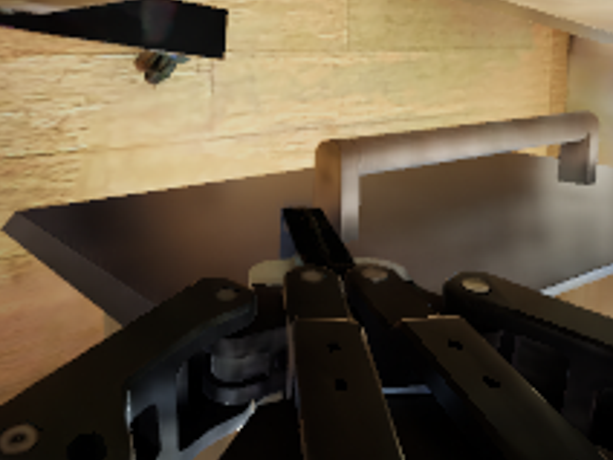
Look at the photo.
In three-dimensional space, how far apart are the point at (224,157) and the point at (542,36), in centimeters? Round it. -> I'd say 93 centimeters.
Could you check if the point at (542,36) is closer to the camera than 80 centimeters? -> Nope
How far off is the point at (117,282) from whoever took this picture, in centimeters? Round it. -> 20 centimeters.
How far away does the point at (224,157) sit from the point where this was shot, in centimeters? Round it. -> Roughly 100 centimeters.
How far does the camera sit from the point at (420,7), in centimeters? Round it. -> Close to 123 centimeters.
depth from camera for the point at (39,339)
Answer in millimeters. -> Around 857 millimeters.
